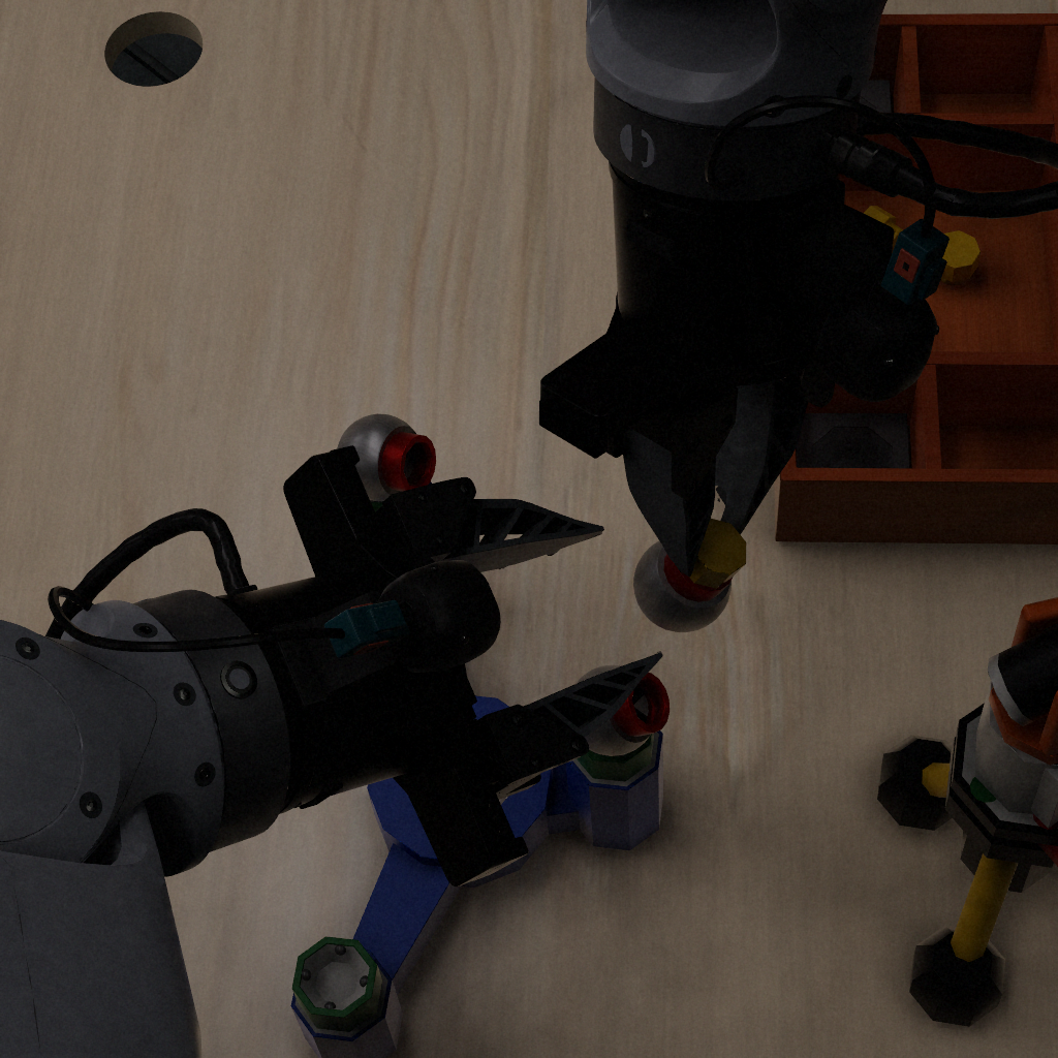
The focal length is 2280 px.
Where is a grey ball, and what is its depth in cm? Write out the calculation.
Position in the image: (670, 594)
Edge pixels: (634, 572), (720, 613)
Apparent size = sqrt((720 - 634)**2 + (613 - 572)**2) = 95 px
Real size ~ 3.3 cm
Distance = focal length * real size / apparent size = 2280 * 3.3 / 95 = 79.2 cm
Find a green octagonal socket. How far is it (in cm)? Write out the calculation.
Position in the image: (330, 1002)
Edge pixels: (310, 947), (365, 1020)
Apparent size = sqrt((365 - 310)**2 + (1020 - 947)**2) = 91 px
Real size ~ 3.4 cm
Distance = focal length * real size / apparent size = 2280 * 3.4 / 91 = 85.2 cm
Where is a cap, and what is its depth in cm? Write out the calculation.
Position in the image: (721, 565)
Edge pixels: (711, 586), (733, 525)
Apparent size = sqrt((733 - 711)**2 + (586 - 525)**2) = 65 px
Real size ~ 2.2 cm
Distance = focal length * real size / apparent size = 2280 * 2.2 / 65 = 77.2 cm
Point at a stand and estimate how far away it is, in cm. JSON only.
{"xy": [961, 966], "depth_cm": 86.4}
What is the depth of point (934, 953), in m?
0.867
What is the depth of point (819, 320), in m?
0.689
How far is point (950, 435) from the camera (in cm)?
101.0
